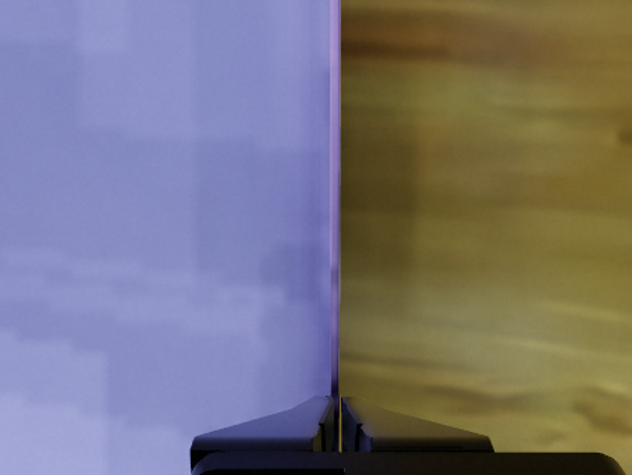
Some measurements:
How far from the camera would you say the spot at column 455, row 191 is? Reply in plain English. It's roughly 27.3 cm from the lens.
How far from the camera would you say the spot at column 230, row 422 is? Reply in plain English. It's roughly 22.9 cm from the lens.
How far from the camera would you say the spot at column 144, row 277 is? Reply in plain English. It's roughly 22.6 cm from the lens.
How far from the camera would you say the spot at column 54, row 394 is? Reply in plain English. It's roughly 24.9 cm from the lens.
